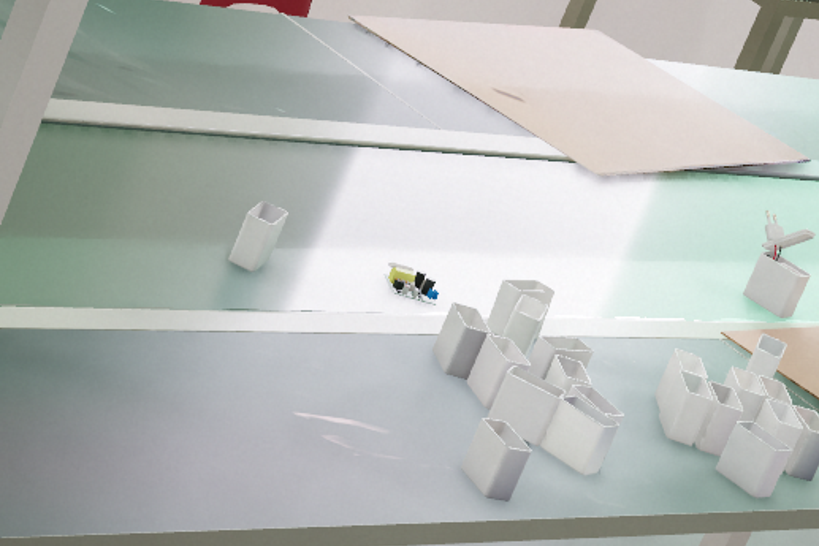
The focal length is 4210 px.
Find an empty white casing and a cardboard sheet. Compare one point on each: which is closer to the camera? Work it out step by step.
Empty white casing: pixel (517, 407), depth ≈ 413.3 cm
Cardboard sheet: pixel (650, 119), depth ≈ 534.0 cm
Depths: 413.3 < 534.0
Closer to the camera: empty white casing
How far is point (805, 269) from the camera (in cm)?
506.0
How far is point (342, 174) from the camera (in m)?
4.681
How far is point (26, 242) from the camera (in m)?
4.098
